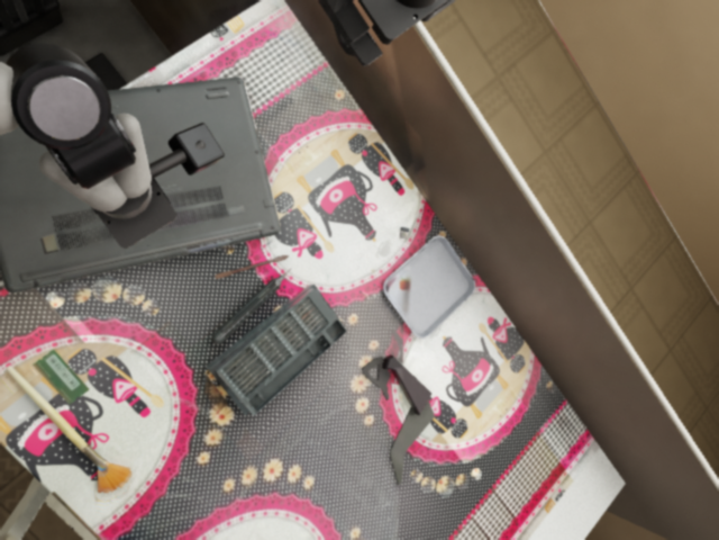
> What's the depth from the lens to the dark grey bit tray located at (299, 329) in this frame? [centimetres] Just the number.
80.5
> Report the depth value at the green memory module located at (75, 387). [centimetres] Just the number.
72.7
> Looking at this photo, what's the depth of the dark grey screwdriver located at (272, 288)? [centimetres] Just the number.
81.5
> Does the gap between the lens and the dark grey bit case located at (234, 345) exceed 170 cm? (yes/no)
No.
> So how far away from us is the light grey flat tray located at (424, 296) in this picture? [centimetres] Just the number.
93.0
